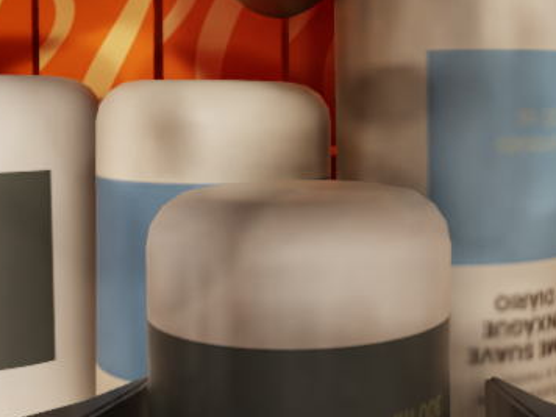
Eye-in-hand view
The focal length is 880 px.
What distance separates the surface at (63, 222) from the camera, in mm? 219mm.
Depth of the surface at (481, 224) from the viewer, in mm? 184mm.
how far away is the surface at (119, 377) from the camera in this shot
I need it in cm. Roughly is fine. 21cm.
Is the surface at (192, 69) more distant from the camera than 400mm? Nope.
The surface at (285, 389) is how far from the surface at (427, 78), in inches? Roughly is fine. 3in.
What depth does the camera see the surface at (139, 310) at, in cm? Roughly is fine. 20cm.
